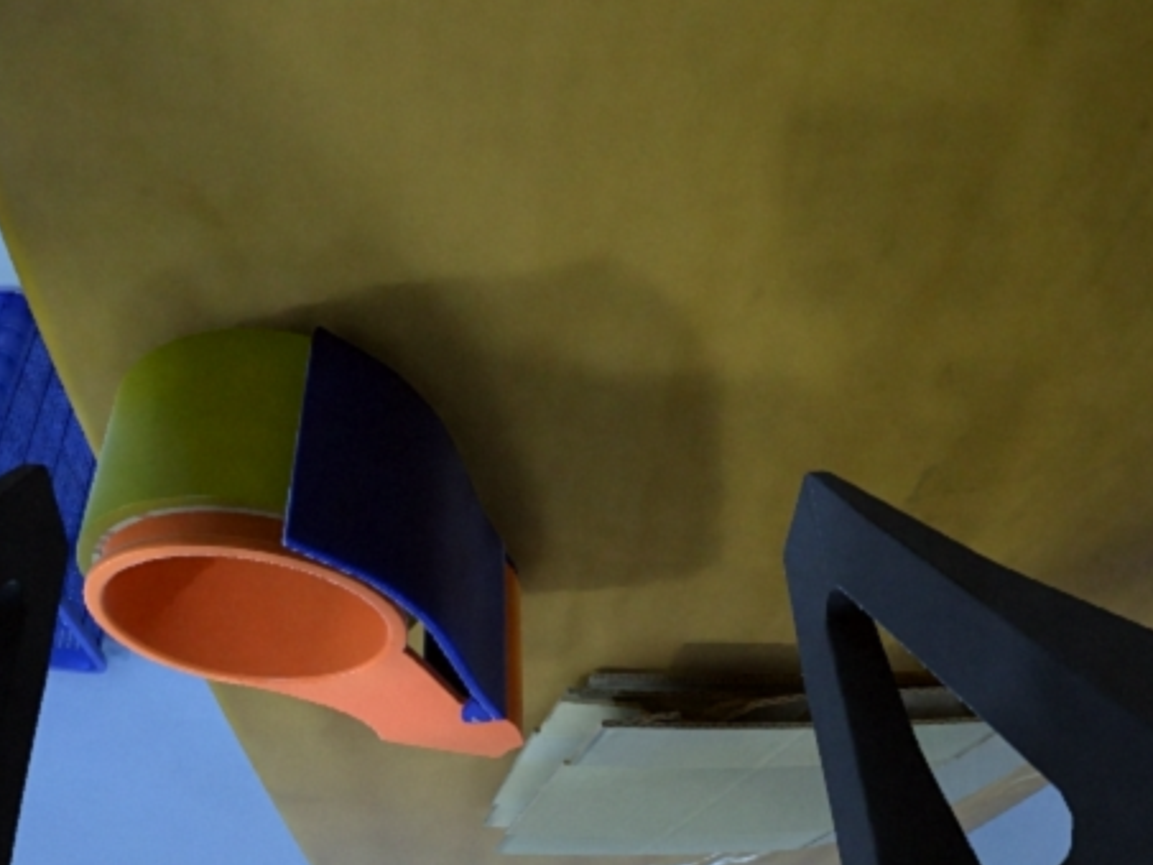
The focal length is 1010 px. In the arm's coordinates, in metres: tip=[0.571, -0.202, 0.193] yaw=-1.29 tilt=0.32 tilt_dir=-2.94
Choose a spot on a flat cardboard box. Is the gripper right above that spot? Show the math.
Flat cardboard box: at (695, 685)
Going straight down, the gripper lands at: (448, 51)
Error right in the picture ≈ 0.105 m
Error up in the picture ≈ -0.284 m
Picture right, in the arm's axes = (cos(yaw), sin(yaw)) = (cos(-1.29), sin(-1.29)) = (0.277, -0.961)
Picture up, in the arm's axes = (-sin(yaw), cos(yaw)) = (0.961, 0.277)
Move = error right × picture right + error up × picture up = 0.105 × (0.277, -0.961) + (-0.284) × (0.961, 0.277) = (-0.244, -0.180) m
Target = tip + move = (0.571, -0.202) + (-0.244, -0.180) = (0.327, -0.382) m
Distance to move = √((-0.244)² + (-0.180)²) = 0.303 m
Lined up (within 0.02 m)? 0.303 ≥ 0.02, so no
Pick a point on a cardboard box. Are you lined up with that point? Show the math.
Cardboard box: at (741, 807)
Going straight down, the gripper lands at: (448, 51)
Error right in the picture ≈ 0.152 m
Error up in the picture ≈ -0.394 m
Picture right, in the arm's axes = (cos(yaw), sin(yaw)) = (cos(-1.29), sin(-1.29)) = (0.277, -0.961)
Picture up, in the arm's axes = (-sin(yaw), cos(yaw)) = (0.961, 0.277)
Move = error right × picture right + error up × picture up = 0.152 × (0.277, -0.961) + (-0.394) × (0.961, 0.277) = (-0.337, -0.255) m
Target = tip + move = (0.571, -0.202) + (-0.337, -0.255) = (0.234, -0.457) m
Distance to move = √((-0.337)² + (-0.255)²) = 0.423 m
Lined up (within 0.02 m)? 0.423 ≥ 0.02, so no
